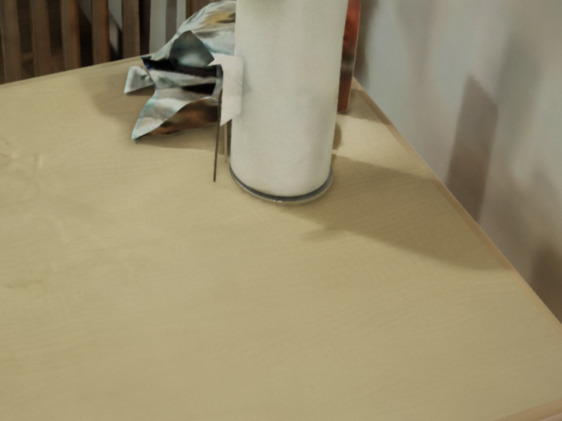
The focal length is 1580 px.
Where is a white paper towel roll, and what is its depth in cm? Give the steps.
Position in the image: (278, 93)
Opposite edges: (222, 88), (338, 100)
Span in the image = √((338 − 222)² + (100 − 88)²) = 117 px
Real span ≈ 13.8 cm
Distance from the camera = focal length × real span / span in the image = 1580 × 13.8 / 117 = 186.4 cm
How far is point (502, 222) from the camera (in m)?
2.049
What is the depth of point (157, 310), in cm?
174.4
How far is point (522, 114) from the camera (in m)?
1.944
